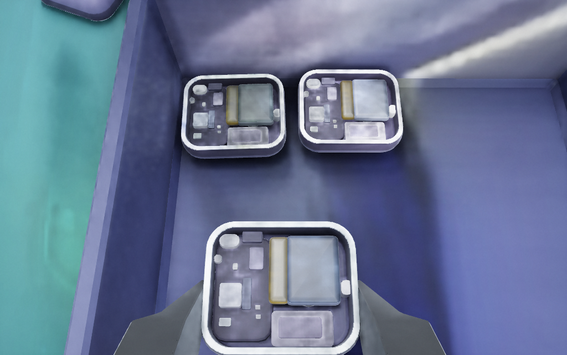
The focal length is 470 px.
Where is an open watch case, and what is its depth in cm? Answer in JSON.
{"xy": [263, 283], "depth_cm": 13.7}
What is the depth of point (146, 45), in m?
0.178
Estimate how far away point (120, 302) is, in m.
0.149
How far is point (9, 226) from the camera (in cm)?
20.0
